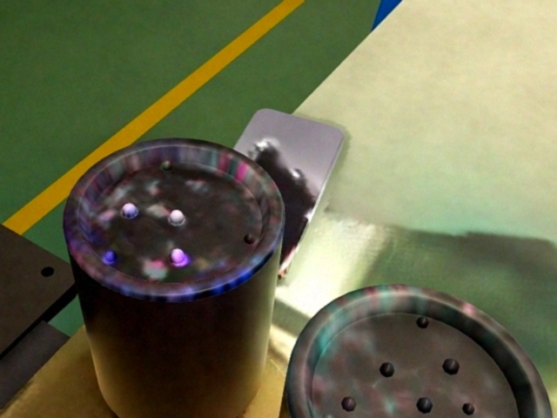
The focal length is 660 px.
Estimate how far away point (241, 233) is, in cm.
21.8
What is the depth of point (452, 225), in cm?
36.1
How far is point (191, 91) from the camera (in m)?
1.639
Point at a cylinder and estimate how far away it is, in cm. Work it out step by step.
Location: (197, 276)
Opposite edges: (74, 277), (277, 277)
Size in pixels = 277 - 74 = 203 px
True size ≈ 6.5 cm
Depth = focal length × true size / size in pixels = 660 × 6.5 / 203 = 21.1 cm
